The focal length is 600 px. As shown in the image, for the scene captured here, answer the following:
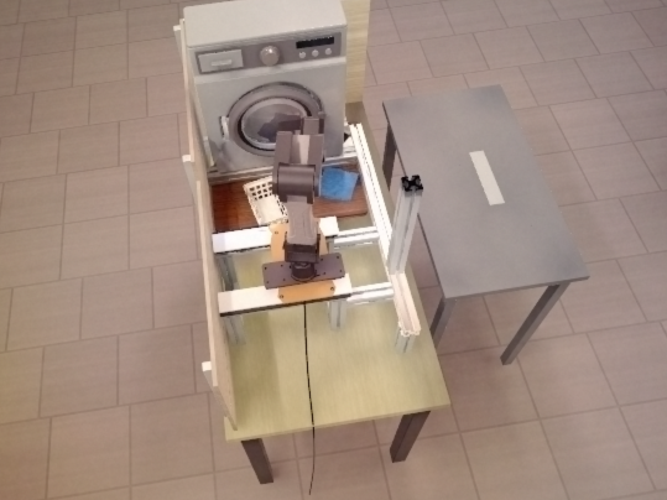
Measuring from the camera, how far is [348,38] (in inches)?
74.02

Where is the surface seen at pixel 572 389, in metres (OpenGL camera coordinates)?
(0.907, -0.531, -2.345)

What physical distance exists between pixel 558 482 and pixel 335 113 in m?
1.526

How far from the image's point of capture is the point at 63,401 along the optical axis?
2.271m

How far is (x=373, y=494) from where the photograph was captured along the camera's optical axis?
6.968 feet

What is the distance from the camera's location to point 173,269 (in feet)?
8.509

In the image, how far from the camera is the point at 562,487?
2156mm

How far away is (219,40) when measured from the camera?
136.8cm

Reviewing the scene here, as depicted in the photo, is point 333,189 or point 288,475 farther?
point 288,475

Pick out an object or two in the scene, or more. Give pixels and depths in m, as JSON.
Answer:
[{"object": "washing machine soap drawer", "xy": [215, 60], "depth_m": 1.401}, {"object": "blue cloth", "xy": [337, 181], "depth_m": 1.754}]

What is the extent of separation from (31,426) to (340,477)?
1.193m

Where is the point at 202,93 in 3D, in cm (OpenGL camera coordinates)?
(-32.4, 38.7, -146.4)

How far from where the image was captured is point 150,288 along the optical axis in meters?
2.540

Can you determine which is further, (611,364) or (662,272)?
(662,272)

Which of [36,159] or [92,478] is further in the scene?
[36,159]

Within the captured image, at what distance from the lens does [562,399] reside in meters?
2.324

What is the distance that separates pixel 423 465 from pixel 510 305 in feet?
2.521

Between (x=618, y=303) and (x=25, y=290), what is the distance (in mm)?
2508
